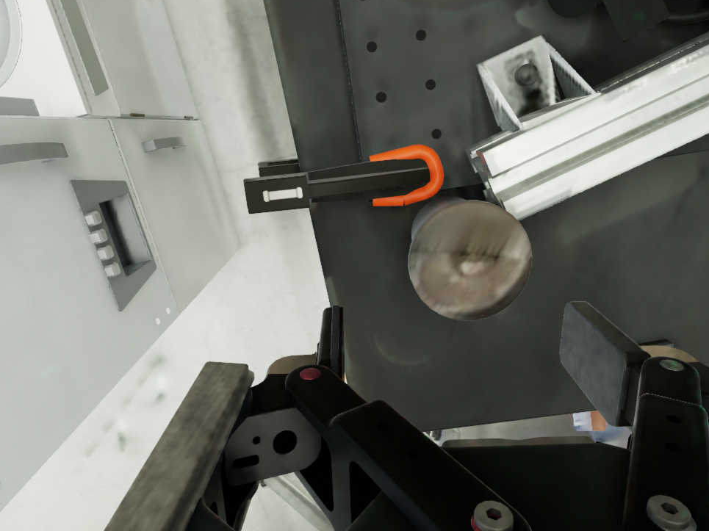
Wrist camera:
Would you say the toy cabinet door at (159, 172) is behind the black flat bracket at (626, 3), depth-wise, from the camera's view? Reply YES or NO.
YES
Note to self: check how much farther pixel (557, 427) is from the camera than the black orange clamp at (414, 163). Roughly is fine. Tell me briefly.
87 cm.
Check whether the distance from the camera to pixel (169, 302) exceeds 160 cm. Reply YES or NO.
NO
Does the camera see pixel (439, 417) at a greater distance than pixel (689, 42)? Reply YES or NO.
YES
